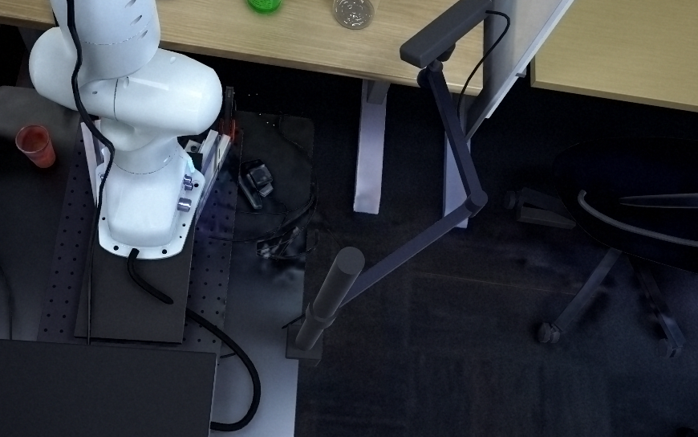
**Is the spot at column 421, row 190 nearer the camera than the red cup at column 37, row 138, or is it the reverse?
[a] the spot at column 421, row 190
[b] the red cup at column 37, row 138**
[b] the red cup at column 37, row 138

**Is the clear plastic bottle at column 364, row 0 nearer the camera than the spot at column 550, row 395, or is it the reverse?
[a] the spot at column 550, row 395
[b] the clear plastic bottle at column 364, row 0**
[b] the clear plastic bottle at column 364, row 0

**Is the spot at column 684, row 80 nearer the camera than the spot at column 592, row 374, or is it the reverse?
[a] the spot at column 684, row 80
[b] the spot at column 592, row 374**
[a] the spot at column 684, row 80

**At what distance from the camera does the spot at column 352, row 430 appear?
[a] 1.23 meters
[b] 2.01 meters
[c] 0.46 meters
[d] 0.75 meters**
[b] 2.01 meters

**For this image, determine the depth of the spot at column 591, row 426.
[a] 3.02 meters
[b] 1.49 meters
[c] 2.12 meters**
[c] 2.12 meters

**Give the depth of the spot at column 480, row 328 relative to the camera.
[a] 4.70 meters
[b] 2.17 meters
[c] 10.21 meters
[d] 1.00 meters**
[b] 2.17 meters

